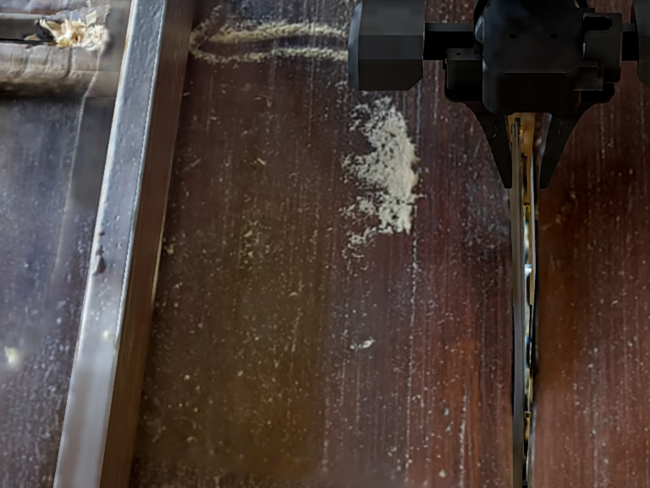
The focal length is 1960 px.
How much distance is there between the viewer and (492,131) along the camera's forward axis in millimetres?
1041

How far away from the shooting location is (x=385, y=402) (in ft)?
3.380

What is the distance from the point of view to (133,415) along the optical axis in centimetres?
100.8

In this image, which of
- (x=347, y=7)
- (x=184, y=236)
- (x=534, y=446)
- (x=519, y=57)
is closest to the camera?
(x=519, y=57)

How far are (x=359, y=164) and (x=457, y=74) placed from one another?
0.107m

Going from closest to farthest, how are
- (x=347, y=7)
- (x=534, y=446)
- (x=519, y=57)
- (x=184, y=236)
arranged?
(x=519, y=57) → (x=534, y=446) → (x=184, y=236) → (x=347, y=7)

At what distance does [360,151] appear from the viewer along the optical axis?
1.105 m

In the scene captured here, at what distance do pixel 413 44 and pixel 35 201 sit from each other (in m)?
0.240

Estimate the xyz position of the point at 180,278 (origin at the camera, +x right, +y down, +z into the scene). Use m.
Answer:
(-0.079, 0.019, 1.070)

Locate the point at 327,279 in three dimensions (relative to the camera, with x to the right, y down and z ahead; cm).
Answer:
(0.2, 1.9, 106.6)

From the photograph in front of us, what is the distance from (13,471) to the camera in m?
1.018

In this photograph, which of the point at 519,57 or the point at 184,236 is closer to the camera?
the point at 519,57

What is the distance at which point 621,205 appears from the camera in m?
1.083

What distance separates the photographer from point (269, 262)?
1.073 metres

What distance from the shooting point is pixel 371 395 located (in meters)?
1.033

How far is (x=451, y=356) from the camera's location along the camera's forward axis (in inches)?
41.02

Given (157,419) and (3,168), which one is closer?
(157,419)

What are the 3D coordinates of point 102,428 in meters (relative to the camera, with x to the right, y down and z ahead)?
(-0.106, 0.088, 0.934)

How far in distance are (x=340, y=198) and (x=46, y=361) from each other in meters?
0.185

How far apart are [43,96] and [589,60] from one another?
0.342 m

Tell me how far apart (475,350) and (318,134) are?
16.0 centimetres

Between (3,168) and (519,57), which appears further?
(3,168)

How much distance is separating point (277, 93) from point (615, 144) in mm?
194
